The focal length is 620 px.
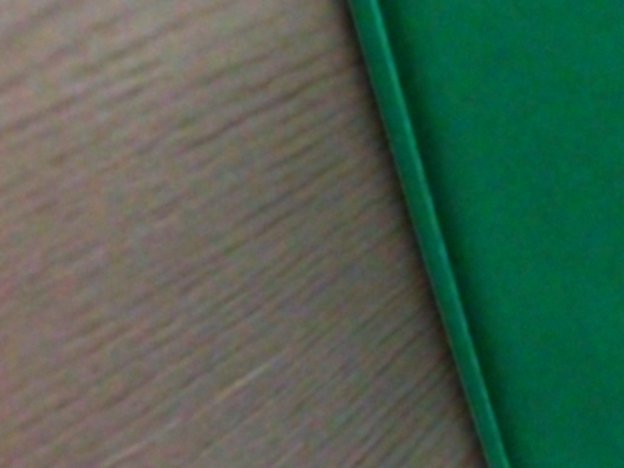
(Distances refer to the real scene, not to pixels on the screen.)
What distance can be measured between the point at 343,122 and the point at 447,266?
0.054 meters

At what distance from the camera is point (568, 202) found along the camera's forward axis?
15.7 centimetres

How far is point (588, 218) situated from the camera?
0.155 metres

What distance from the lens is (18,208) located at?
137 millimetres

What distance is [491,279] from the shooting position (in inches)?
7.56

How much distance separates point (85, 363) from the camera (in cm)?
14.9

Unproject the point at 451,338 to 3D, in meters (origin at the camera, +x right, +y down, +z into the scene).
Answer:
(0.047, 0.035, 0.203)

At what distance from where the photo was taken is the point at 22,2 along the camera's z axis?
13.2 cm

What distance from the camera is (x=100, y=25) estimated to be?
0.457ft

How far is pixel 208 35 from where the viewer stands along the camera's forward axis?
15.1cm

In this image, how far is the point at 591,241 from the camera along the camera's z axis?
158 millimetres

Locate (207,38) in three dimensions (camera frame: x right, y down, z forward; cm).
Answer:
(-2.3, -4.6, 15.1)

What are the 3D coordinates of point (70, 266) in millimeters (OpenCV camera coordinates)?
(-49, 6, 144)

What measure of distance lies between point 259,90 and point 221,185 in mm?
26
